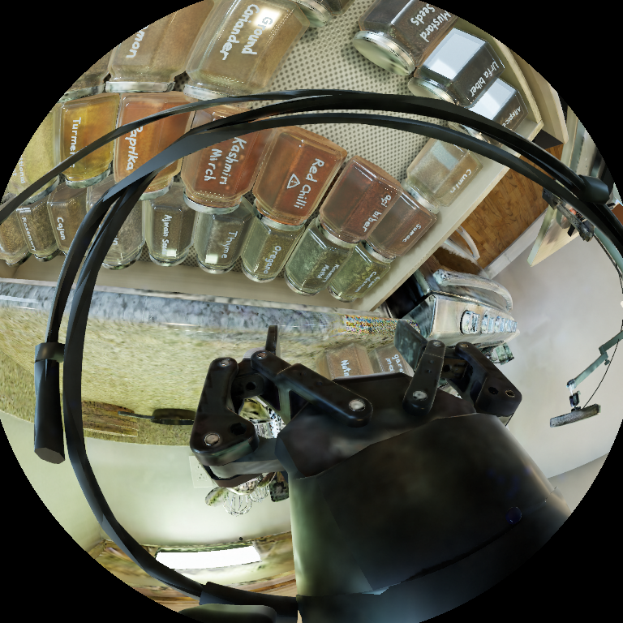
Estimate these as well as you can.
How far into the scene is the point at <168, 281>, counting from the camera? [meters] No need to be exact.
0.28 m, roughly.
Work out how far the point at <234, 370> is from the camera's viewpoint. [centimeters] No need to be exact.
It's 10 cm away.
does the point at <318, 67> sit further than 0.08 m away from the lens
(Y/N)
Y.
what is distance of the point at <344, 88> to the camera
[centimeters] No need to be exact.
It's roughly 15 cm from the lens.
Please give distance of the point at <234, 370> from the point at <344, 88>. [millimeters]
Close to 272 mm.
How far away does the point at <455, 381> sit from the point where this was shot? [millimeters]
Around 118 mm.
